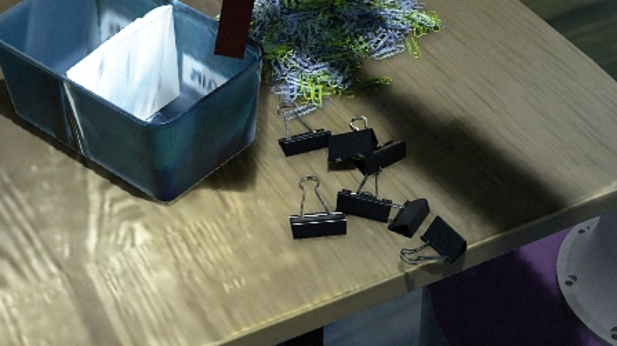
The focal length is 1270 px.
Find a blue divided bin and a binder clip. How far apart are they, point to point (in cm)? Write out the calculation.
Blue divided bin: at (80, 70), depth ≈ 100.6 cm
Binder clip: at (412, 224), depth ≈ 96.6 cm
Difference across the image ≈ 28.2 cm
Depth difference = 100.6 − 96.6 = 4.0 cm
Straight-line distance = √(difference across the image² + depth difference²) = √(28.2² + 4.0²) = 28.5 cm
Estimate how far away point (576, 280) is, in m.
1.476
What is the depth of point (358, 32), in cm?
115.8
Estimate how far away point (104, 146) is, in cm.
101.7
